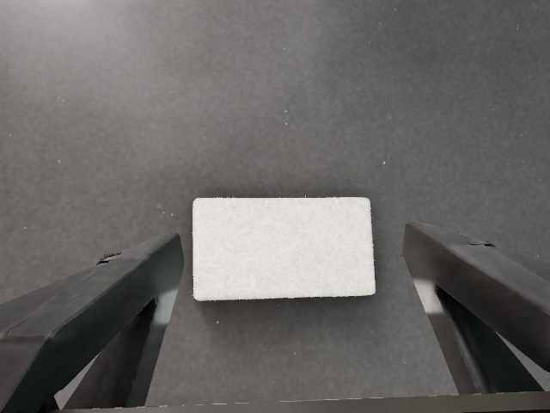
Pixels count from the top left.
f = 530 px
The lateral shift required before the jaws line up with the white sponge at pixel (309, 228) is 16mm right.
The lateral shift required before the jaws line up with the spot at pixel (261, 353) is 13mm left.
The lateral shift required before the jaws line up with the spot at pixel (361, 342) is 50mm right.
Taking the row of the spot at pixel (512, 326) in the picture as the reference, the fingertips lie above it.
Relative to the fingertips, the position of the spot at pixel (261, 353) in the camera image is lower.
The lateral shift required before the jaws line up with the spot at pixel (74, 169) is 126mm left.
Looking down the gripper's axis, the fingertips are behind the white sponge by 124mm.
